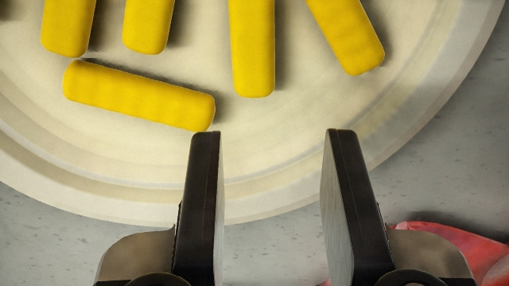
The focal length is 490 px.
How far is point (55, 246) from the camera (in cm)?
19.9
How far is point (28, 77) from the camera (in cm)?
15.2
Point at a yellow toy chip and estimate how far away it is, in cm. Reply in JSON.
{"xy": [339, 24], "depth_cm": 13.2}
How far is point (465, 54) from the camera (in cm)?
13.4
